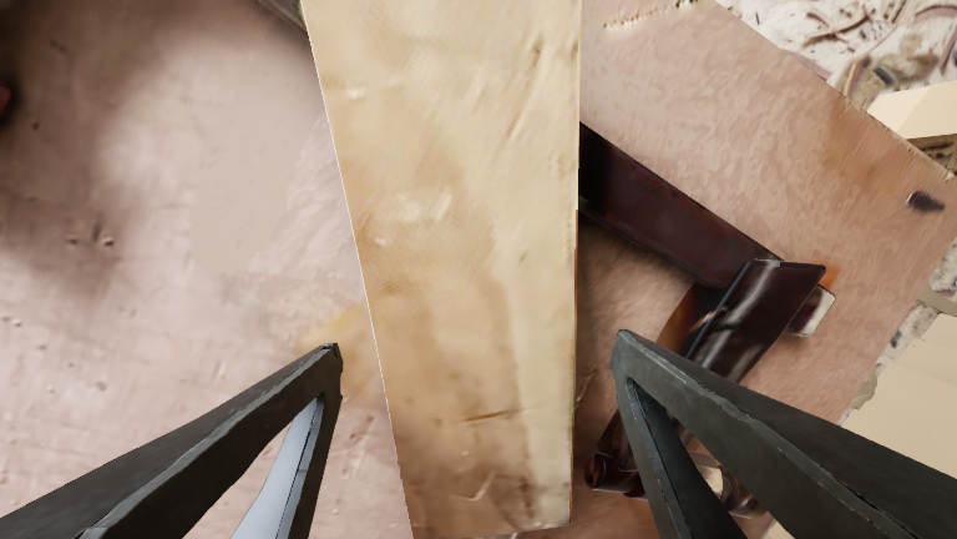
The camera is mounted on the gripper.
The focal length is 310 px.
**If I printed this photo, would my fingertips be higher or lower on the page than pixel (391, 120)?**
lower

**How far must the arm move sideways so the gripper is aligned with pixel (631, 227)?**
right: 54 mm

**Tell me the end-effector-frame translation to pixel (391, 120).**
left: 18 mm, up: 65 mm, forward: 7 mm

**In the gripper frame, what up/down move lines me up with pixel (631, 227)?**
up: 29 mm

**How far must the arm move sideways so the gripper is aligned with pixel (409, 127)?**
left: 14 mm

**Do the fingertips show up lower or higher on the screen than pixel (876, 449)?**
higher

